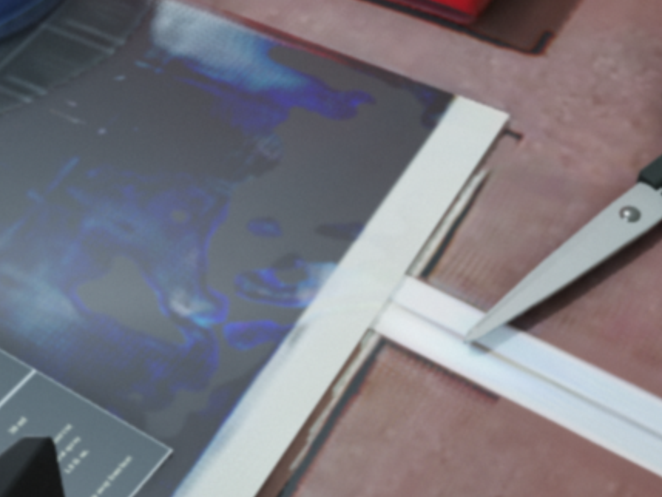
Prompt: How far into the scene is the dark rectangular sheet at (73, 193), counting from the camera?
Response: That's 326 millimeters.

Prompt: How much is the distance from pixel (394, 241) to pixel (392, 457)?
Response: approx 63 millimeters

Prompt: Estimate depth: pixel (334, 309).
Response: Its depth is about 300 millimeters.

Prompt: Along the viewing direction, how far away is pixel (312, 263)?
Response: 309 millimeters.

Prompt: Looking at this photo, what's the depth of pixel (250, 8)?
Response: 375 millimeters or so.

